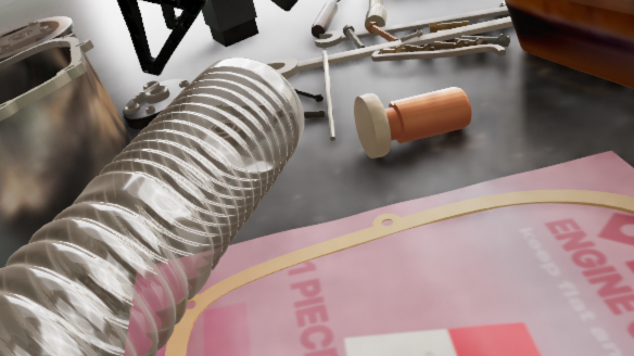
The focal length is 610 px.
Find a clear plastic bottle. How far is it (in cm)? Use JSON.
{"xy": [97, 347], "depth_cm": 23.2}
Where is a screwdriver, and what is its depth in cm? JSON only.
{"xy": [324, 15], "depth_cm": 57.5}
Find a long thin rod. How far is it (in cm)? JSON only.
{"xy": [332, 122], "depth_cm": 42.4}
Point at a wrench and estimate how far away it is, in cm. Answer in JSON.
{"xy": [344, 55], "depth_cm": 51.0}
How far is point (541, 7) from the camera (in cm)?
39.5
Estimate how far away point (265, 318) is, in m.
0.286
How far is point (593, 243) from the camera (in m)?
0.271
